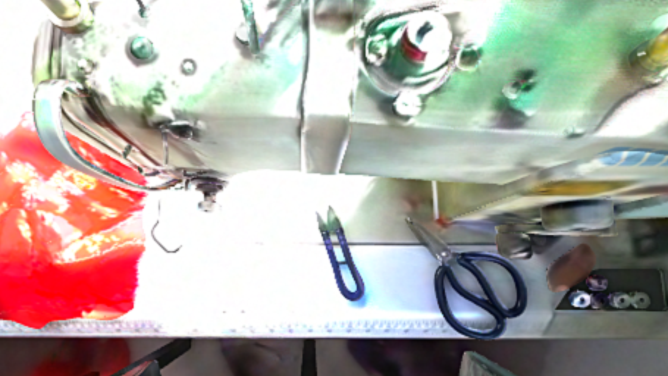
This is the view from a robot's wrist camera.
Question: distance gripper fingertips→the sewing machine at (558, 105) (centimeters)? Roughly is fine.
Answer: Something like 19 cm.

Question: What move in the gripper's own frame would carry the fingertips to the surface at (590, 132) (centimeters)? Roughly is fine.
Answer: 16 cm right, 7 cm up and 10 cm forward, gripper frame.

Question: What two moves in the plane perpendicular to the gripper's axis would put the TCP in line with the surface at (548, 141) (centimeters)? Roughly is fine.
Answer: The sideways and vertical offset from the gripper's axis to the surface at (548, 141) is 14 cm right and 7 cm up.

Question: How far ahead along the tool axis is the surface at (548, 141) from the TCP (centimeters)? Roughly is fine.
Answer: 11 cm ahead.

